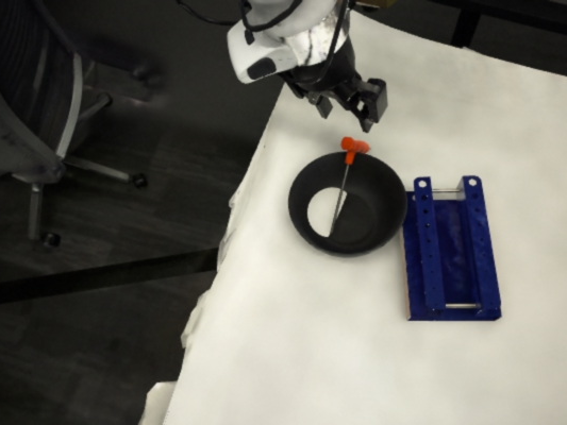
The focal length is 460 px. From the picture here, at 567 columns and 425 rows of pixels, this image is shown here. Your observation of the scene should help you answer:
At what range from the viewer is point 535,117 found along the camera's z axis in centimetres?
76.1

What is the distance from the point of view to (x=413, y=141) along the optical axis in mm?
766

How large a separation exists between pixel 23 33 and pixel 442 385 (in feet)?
4.48

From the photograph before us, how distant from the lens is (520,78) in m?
0.80

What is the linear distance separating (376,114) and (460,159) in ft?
0.89

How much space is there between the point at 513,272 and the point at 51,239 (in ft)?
5.22

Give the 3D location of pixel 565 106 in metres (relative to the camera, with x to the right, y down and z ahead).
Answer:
(0.475, -0.178, 0.764)

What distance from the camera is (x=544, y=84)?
78.5 cm

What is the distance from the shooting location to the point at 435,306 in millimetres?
575

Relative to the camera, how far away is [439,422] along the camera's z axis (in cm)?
59.5

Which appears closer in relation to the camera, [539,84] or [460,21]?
[539,84]

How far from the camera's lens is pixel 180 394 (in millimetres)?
636

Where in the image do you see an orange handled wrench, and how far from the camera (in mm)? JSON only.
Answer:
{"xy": [359, 147], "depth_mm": 681}

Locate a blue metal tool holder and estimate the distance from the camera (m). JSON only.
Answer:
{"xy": [442, 287], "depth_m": 0.584}

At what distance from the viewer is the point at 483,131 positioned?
29.95 inches

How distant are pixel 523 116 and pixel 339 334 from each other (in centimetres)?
48.1

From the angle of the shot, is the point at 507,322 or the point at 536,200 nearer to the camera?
the point at 507,322

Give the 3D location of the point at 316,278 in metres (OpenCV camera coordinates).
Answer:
(0.050, 0.100, 0.686)

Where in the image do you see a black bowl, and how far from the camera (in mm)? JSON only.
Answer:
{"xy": [378, 193], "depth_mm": 718}

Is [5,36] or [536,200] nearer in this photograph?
[536,200]
